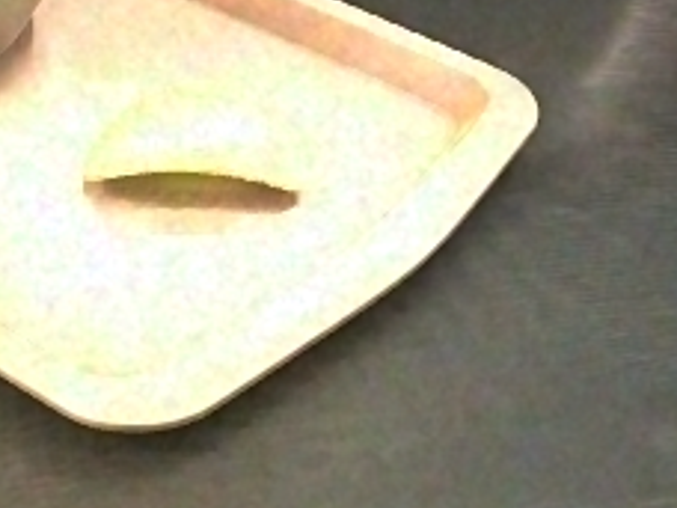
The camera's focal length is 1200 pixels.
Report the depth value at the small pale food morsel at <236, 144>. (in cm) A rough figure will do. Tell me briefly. 27 cm, roughly.
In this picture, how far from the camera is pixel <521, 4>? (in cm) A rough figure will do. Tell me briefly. 35 cm or so.
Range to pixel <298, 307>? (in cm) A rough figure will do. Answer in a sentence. The depth is 23 cm.
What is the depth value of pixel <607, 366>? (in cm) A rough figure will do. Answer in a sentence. The camera is 24 cm from pixel <607, 366>.
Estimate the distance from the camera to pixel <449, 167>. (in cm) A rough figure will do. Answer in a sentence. That's 26 cm.
